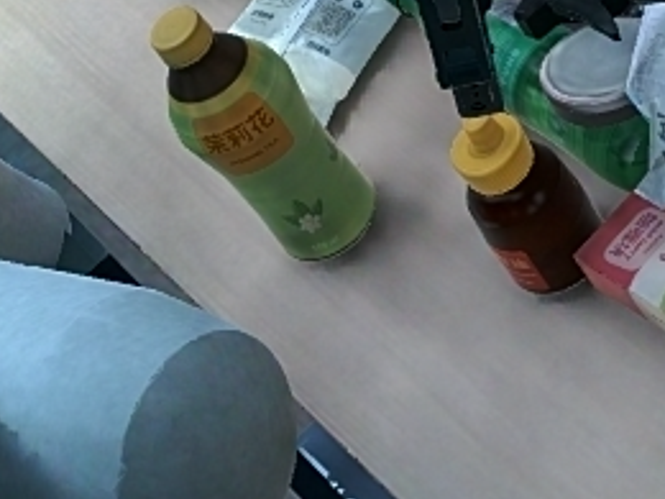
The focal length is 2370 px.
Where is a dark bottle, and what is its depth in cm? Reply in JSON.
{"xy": [528, 216], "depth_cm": 124.0}
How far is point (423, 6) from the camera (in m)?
1.049
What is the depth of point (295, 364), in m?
1.340
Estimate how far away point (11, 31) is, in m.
1.647
